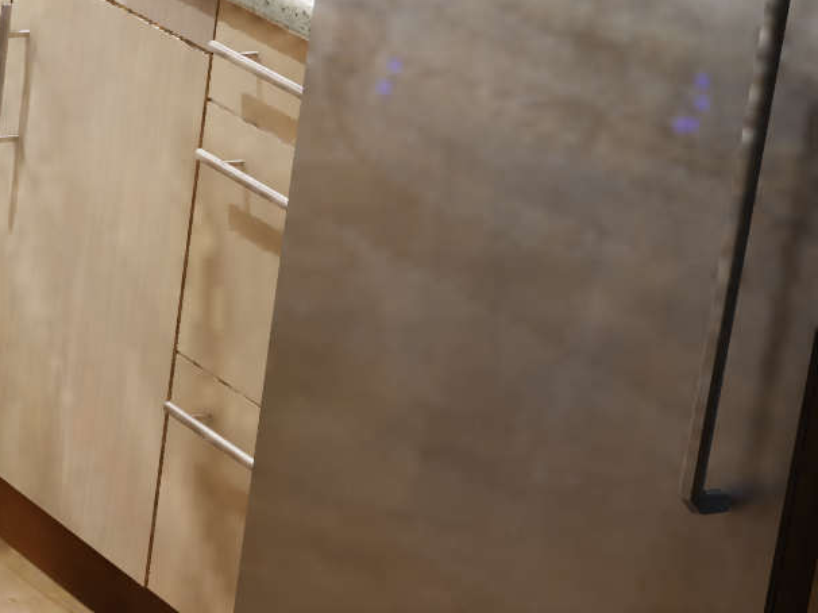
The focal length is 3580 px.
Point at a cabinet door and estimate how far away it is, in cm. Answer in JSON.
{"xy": [105, 250], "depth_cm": 411.0}
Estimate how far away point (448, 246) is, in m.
3.37
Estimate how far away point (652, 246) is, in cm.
312.5
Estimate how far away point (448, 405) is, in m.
3.39
